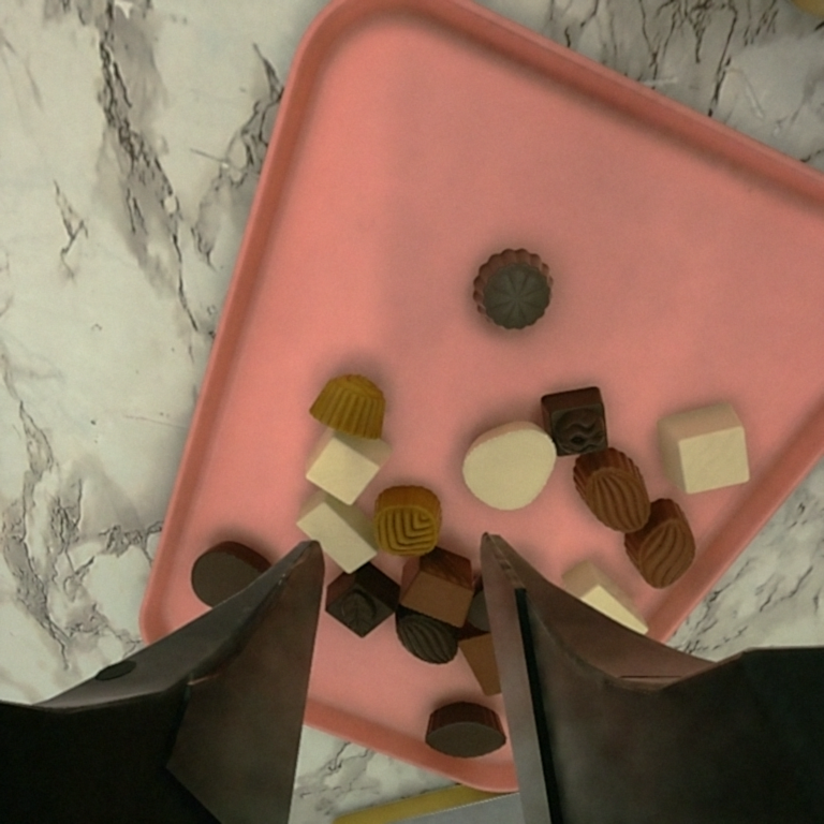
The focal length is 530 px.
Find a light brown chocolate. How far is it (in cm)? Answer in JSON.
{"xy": [350, 397], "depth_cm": 19.2}
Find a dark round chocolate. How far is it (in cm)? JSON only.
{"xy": [502, 290], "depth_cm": 17.6}
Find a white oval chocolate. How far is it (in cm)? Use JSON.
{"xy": [497, 476], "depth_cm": 20.6}
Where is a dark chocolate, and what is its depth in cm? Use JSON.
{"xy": [486, 735], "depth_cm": 26.2}
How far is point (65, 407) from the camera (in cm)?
23.2
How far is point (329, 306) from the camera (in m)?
0.202
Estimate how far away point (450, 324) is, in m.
0.200
